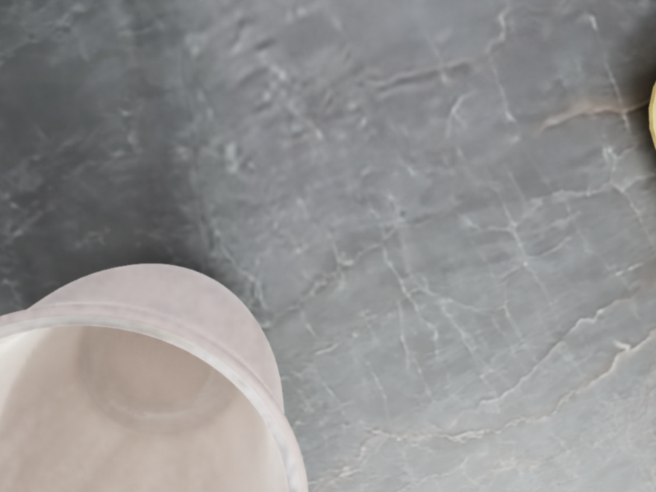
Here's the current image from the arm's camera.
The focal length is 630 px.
Q: Tell me the distance from the viewpoint to point x=79, y=484. Give it in centimetres. Tell me briefly.
A: Somewhere near 18.6 cm.
Q: Tell me the distance from the viewpoint to point x=542, y=37. Give it in centimetres. Tell me briefly.
A: Somewhere near 21.7 cm.
Q: Tell me the distance from the viewpoint to point x=226, y=481. Give it in centimetres. Tell me briefly.
A: Somewhere near 18.5 cm.
